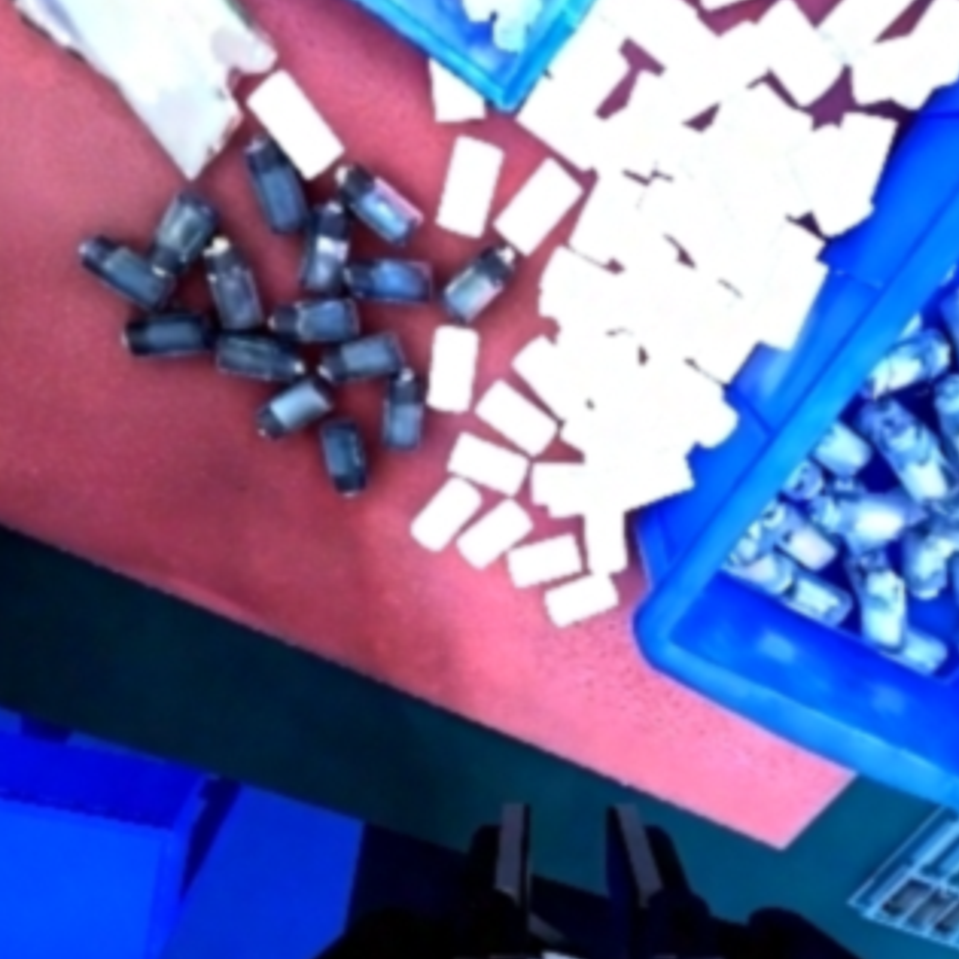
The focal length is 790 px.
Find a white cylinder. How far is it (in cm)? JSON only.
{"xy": [805, 47], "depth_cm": 21.1}
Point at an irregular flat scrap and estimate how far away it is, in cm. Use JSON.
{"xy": [229, 50], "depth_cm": 21.6}
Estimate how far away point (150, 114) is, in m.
0.22
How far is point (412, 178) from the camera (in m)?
0.23
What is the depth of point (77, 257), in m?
0.24
